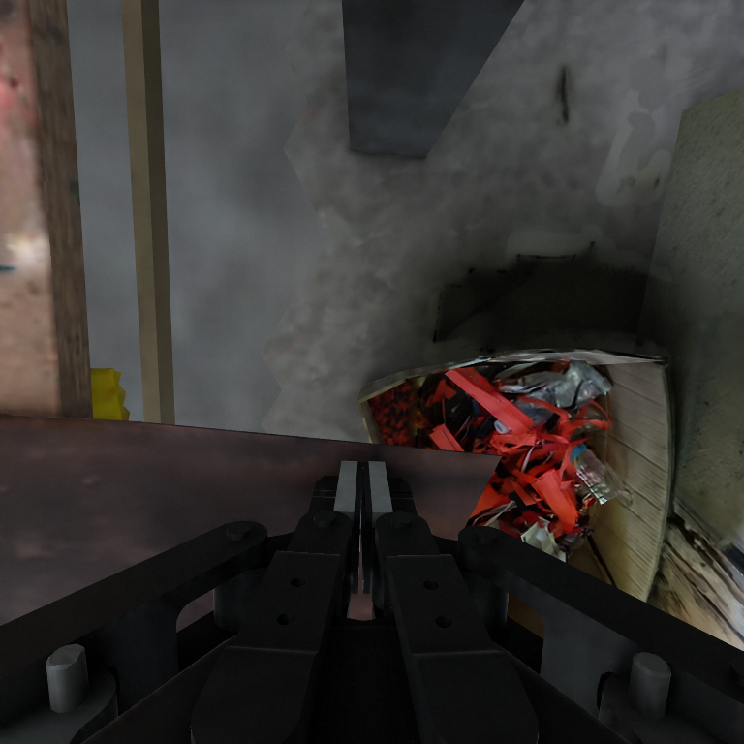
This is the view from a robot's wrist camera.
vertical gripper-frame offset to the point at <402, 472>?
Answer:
5 mm up.
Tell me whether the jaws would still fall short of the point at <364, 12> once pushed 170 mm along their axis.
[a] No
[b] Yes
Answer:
b
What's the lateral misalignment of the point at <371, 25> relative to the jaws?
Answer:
9 mm to the right.
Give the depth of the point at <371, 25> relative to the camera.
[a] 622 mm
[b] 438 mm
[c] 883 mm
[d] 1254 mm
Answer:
b
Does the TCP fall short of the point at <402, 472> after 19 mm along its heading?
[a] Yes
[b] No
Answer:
b
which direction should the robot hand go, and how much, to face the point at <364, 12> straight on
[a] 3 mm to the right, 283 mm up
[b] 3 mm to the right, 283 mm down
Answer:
a
